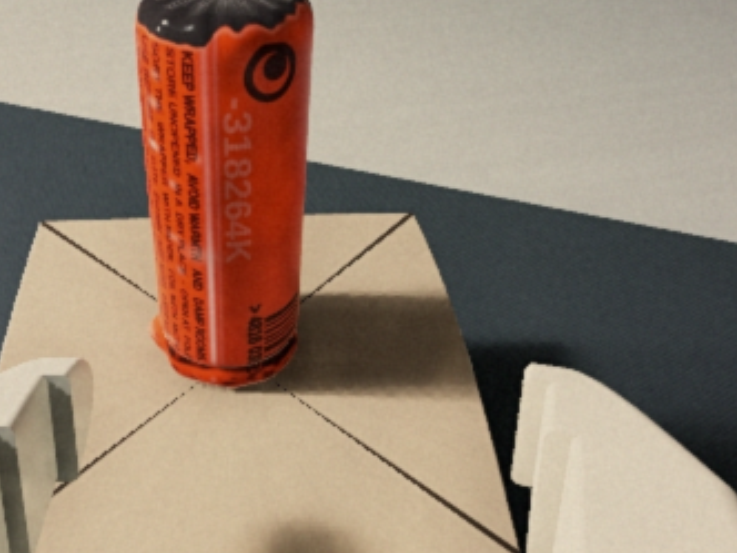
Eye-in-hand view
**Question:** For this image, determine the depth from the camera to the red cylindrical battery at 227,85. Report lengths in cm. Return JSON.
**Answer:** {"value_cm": 8.3}

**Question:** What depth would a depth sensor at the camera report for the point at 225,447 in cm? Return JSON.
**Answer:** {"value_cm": 10.6}

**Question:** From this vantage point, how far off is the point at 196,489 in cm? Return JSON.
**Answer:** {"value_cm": 10.1}

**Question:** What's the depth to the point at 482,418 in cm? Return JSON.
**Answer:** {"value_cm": 11.4}

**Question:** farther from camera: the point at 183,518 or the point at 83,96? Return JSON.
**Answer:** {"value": "point at 83,96"}

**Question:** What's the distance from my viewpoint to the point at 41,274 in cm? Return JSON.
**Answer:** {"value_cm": 12.7}

